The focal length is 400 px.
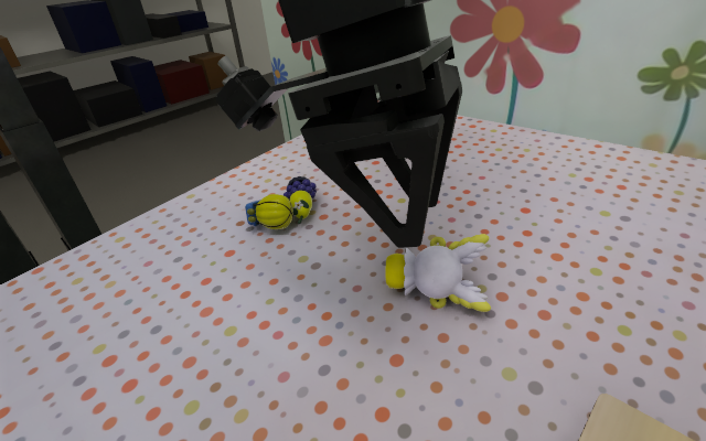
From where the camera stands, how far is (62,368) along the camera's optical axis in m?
0.271

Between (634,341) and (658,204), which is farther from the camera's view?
(658,204)

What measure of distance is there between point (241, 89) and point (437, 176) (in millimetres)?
134

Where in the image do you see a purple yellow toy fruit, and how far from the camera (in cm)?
(299, 192), 40.0 cm

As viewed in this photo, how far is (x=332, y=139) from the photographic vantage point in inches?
7.67

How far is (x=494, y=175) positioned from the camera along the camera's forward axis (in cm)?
44.6

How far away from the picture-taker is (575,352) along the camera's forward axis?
25.6 centimetres

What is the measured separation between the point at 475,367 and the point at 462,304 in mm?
45

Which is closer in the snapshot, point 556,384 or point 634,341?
point 556,384

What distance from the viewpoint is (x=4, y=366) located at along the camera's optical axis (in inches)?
10.85

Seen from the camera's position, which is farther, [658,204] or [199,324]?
[658,204]

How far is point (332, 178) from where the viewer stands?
21.1cm

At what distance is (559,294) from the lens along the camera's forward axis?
0.296 metres

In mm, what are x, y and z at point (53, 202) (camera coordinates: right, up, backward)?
(-432, 26, -578)

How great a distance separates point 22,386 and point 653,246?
47.9cm

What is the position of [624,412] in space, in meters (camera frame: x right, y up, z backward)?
(0.116, -0.082, -0.172)

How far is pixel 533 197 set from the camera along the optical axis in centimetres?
40.5

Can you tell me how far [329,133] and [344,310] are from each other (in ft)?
0.492
